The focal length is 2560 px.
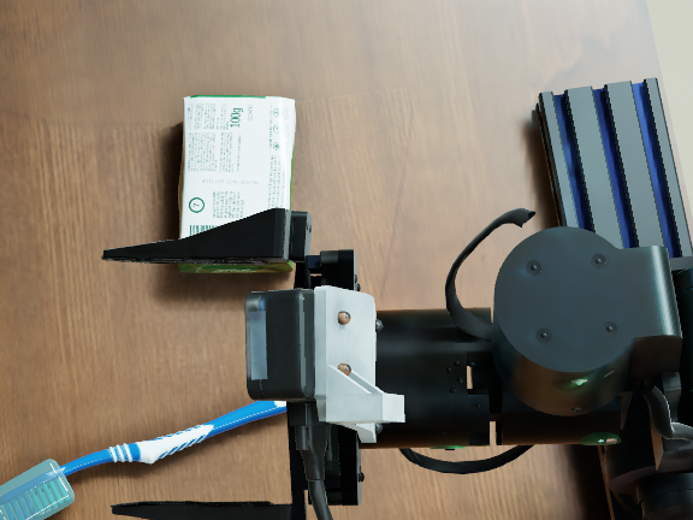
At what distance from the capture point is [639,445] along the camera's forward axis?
3.525 ft

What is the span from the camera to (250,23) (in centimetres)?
130.4

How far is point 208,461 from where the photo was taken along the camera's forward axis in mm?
1228

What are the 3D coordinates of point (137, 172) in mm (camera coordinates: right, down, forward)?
(-104, -43, 1276)

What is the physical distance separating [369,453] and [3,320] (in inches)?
7.49

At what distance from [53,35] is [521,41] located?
0.238 meters

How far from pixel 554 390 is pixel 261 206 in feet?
1.010

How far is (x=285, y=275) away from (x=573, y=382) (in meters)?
0.330

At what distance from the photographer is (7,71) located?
1.291 meters

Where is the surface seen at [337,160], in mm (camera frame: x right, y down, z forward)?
(-5, -50, 1281)

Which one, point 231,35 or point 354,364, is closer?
point 354,364

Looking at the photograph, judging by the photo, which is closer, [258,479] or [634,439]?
[634,439]

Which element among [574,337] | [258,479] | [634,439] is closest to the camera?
[574,337]

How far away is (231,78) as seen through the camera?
4.245 feet

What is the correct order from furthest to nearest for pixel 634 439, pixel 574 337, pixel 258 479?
1. pixel 258 479
2. pixel 634 439
3. pixel 574 337

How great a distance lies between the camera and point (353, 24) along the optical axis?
4.283 ft

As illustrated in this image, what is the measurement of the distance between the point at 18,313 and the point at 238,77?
165 mm

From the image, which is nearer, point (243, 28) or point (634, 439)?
point (634, 439)

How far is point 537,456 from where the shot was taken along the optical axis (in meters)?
1.234

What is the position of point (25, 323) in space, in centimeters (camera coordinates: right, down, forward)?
(-15.6, 3.1, 124.8)

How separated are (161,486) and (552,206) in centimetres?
24.0

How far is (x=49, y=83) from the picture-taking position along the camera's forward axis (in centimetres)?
129.0

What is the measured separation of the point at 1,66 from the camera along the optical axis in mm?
1292
